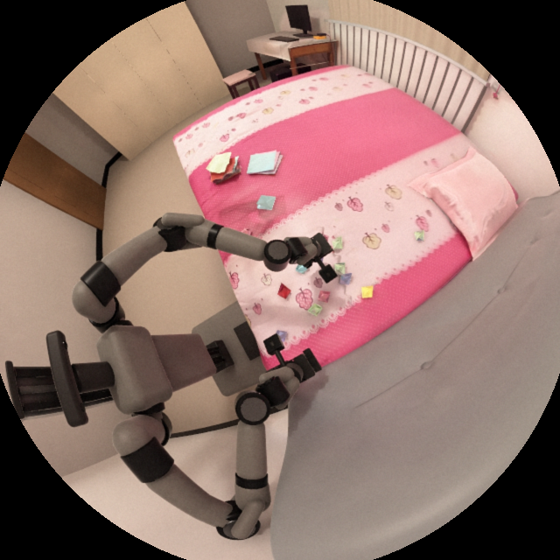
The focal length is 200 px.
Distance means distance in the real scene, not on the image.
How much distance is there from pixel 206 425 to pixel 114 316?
4.304ft

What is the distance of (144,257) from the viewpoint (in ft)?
1.293

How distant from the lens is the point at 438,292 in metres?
0.601

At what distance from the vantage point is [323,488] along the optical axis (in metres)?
0.184

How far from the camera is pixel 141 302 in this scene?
1505 millimetres

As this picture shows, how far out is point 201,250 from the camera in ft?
4.804

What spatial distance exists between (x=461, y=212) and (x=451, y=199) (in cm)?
7.0

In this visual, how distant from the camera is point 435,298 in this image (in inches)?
22.72

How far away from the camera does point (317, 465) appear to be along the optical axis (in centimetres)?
24.4

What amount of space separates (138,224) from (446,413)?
8.008 ft

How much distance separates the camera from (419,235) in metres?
0.681

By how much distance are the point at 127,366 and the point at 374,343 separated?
2.231 feet

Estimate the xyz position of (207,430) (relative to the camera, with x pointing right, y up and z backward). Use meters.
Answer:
(-0.508, -1.055, -1.095)

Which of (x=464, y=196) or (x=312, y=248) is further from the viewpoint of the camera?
(x=464, y=196)

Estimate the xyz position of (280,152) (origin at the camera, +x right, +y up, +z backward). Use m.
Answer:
(0.002, 0.664, -0.919)

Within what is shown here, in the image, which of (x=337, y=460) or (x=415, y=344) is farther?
(x=415, y=344)
